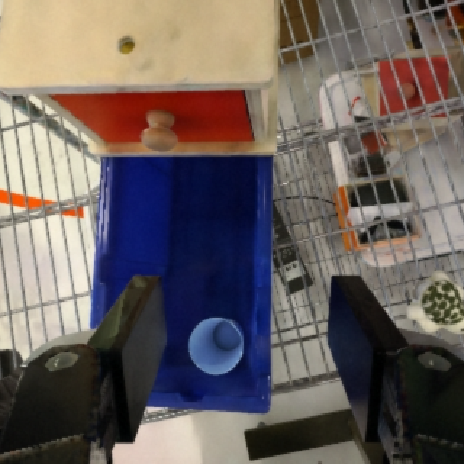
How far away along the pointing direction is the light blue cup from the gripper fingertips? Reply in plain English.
Projected onto the approach axis, the distance from the fingertips to the light blue cup comes to 256 millimeters.
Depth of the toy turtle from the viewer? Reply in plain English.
The toy turtle sits 369 millimeters from the camera.
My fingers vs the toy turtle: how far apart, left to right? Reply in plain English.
I need to move sideways to line up with the toy turtle, and the move is 187 millimeters to the right.
